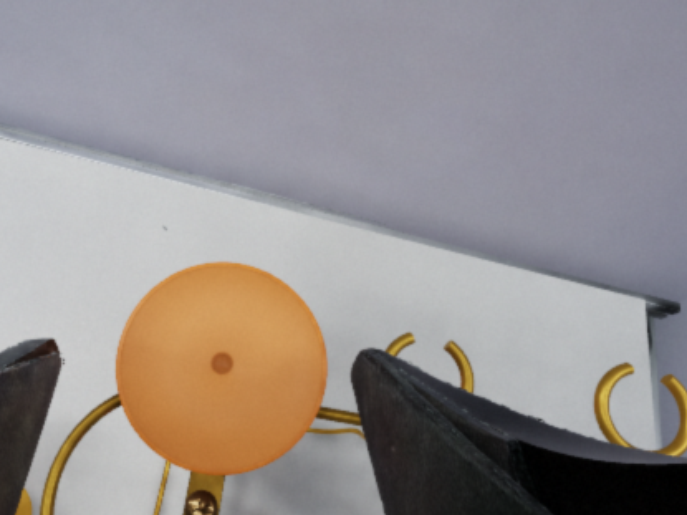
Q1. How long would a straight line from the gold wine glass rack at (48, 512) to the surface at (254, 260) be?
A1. 433 millimeters

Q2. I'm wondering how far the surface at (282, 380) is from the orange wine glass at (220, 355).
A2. 24 millimeters

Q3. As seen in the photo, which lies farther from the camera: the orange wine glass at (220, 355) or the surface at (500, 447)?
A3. the orange wine glass at (220, 355)

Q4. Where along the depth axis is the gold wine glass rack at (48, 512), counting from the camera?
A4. 136 millimeters

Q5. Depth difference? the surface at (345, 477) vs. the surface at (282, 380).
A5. 309 millimeters

